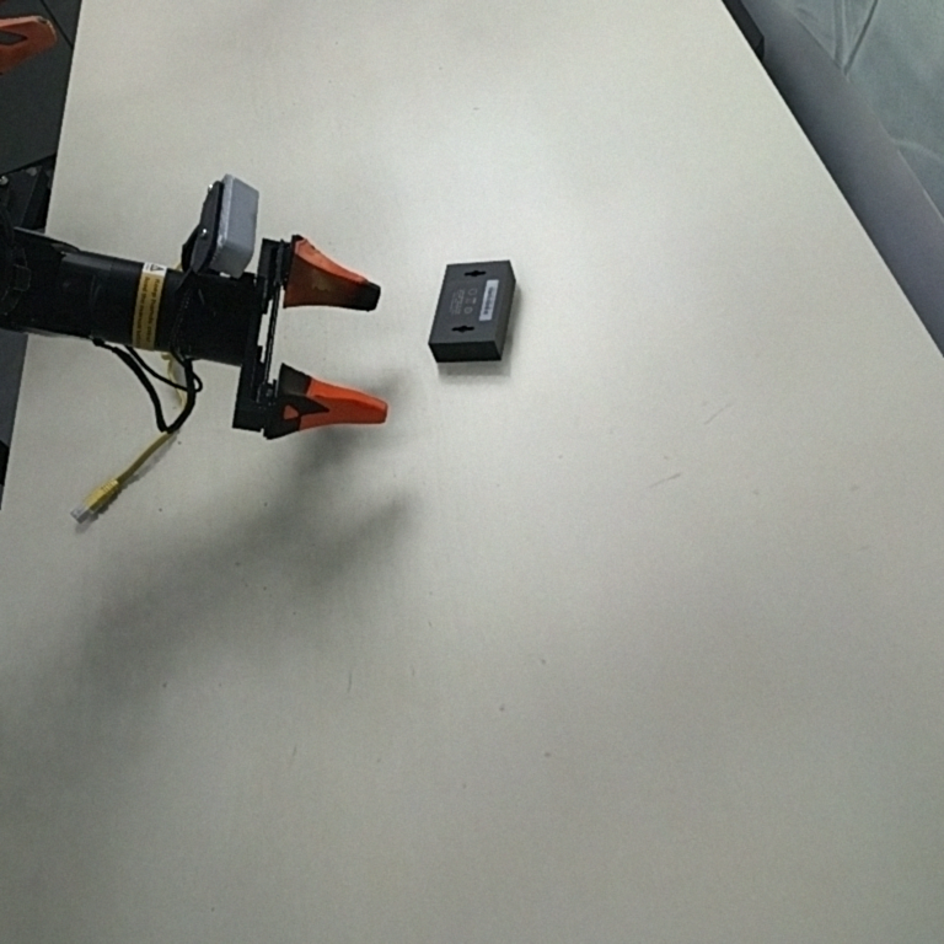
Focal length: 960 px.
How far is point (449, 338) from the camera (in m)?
0.714
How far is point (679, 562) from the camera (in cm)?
59.2
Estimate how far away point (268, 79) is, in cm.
102.4
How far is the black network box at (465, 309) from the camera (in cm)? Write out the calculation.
Actual span: about 5.6 cm
Opposite edges: (436, 304), (508, 317)
Span in the image = sqrt((508 - 436)^2 + (317 - 304)^2) = 73 px
Distance = focal length * actual span / span in the image = 960 * 5.6 / 73 = 73.6 cm
